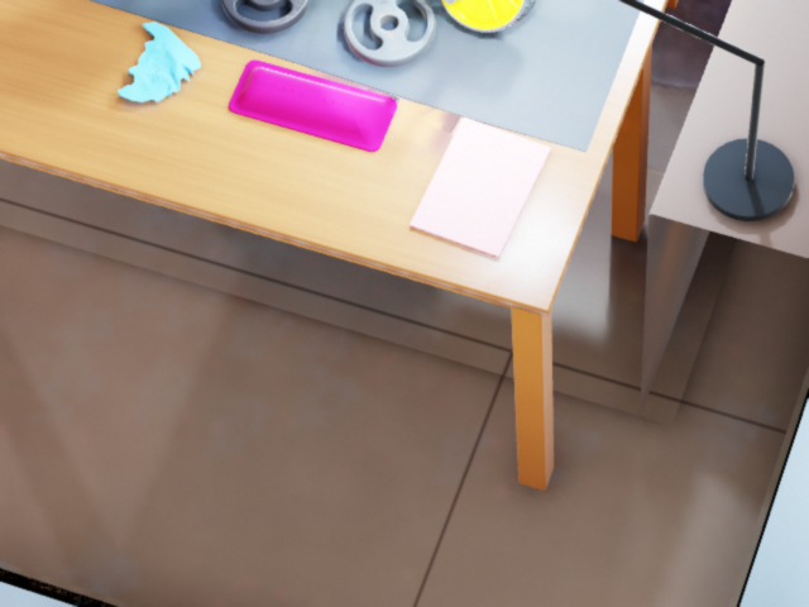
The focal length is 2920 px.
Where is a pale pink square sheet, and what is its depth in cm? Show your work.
Location: (475, 182)
Endpoints: (438, 167), (523, 207)
Span in the image = √((523 - 438)² + (207 - 167)²) = 94 px
True span ≈ 15.0 cm
Distance from the camera = focal length × true span / span in the image = 2920 × 15.0 / 94 = 466.0 cm
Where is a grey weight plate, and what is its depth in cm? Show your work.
Location: (392, 39)
Endpoints: (343, 33), (434, 33)
Span in the image = 434 - 343 = 91 px
True span ≈ 14.4 cm
Distance from the camera = focal length × true span / span in the image = 2920 × 14.4 / 91 = 462.1 cm
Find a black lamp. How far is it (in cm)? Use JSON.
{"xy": [752, 183], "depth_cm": 448.2}
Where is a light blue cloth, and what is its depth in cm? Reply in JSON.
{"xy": [164, 53], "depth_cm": 463.5}
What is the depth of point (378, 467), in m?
5.105
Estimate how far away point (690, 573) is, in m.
4.981
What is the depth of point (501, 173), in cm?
450.4
